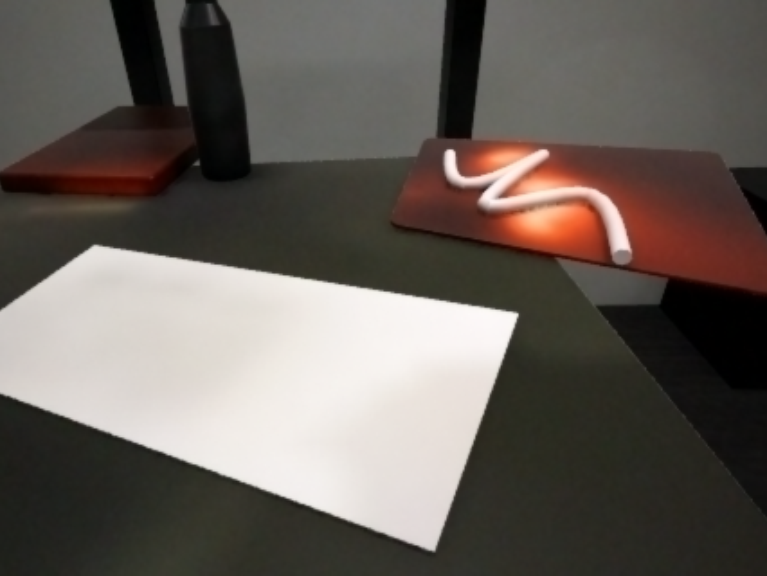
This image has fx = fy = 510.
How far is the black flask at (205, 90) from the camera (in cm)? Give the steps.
Physical span: about 4.6 cm
Endpoints: (185, 93), (242, 86)
Span in pixels = sqrt((242 - 185)^2 + (93 - 86)^2) = 57 px
Depth = focal length * physical span / span in pixels = 510 * 4.6 / 57 = 41.2 cm
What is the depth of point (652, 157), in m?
0.44
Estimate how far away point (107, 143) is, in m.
0.49
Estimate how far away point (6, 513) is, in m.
0.17
